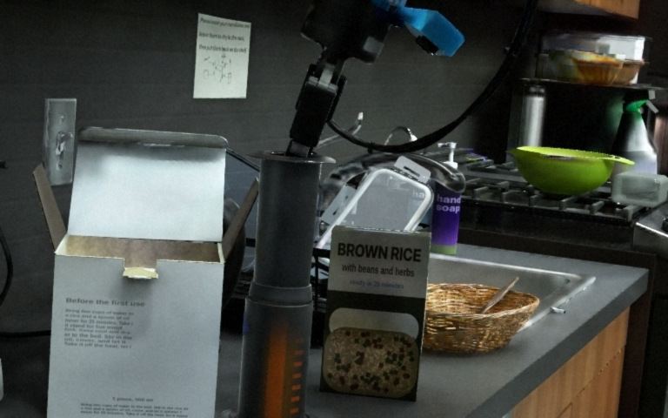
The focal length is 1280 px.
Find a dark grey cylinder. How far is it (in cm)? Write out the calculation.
Pixel: (289, 180)
Edge pixels: (290, 156), (290, 302)
Size in pixels = 302 - 156 = 146 px
True size ≈ 13.5 cm
Distance = focal length · true size / size in pixels = 1280 · 13.5 / 146 = 118.4 cm
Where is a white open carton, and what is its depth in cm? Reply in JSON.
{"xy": [133, 359], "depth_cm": 118.8}
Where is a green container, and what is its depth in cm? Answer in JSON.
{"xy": [546, 168], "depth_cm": 247.0}
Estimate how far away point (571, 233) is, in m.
2.40
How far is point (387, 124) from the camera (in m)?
2.75
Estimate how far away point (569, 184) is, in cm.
247.6
